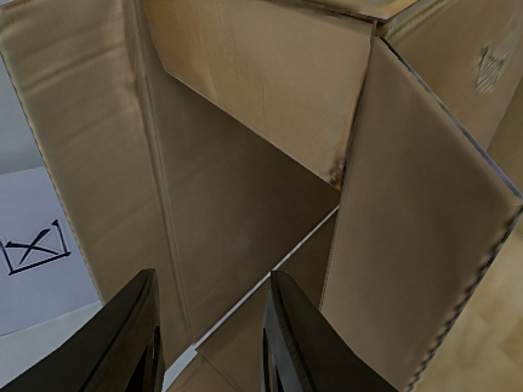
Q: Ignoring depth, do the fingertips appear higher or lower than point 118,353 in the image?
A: Higher.
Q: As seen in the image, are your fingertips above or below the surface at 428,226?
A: Below.
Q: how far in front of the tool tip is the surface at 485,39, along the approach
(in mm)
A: ~129 millimetres.
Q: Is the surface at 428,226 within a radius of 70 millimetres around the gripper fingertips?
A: Yes.
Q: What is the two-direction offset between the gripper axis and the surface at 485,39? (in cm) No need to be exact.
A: Right by 12 centimetres, up by 3 centimetres.
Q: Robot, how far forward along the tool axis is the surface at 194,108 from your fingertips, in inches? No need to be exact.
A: ~7 inches.
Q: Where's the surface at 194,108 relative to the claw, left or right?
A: Left.
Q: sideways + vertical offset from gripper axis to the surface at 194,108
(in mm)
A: Left by 15 millimetres, down by 15 millimetres.
